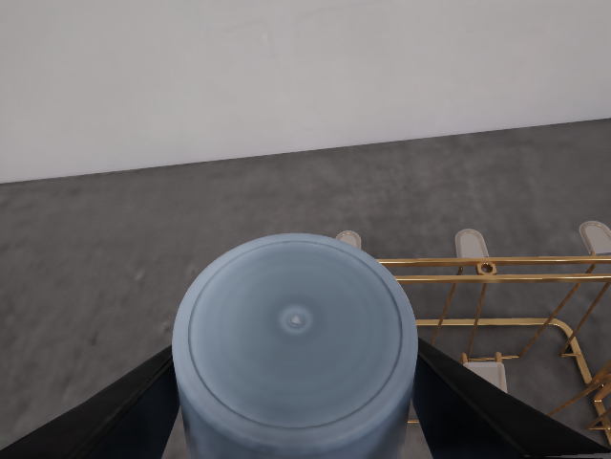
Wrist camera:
**Question:** Tell me how far into the scene pixel (22, 328) sits, measured from the camera.
**Answer:** 458 millimeters

**Question:** Q: distance between pixel (356, 195) and pixel (22, 328)?
**Answer:** 414 millimeters

**Question:** What is the depth value of pixel (218, 243)?
**Answer:** 500 millimeters

**Question:** How far is pixel (387, 233) from where the picture was taken?
**Answer:** 474 millimeters

**Question:** From this vantage point, how far off is the gold cup holder at (465, 242)?
**Answer:** 278 millimeters

**Question:** which is deeper pixel (216, 294) or pixel (326, 169)
**Answer:** Pixel (326, 169)

**Question:** Depth estimate for pixel (163, 234), please.
**Answer:** 522 millimeters

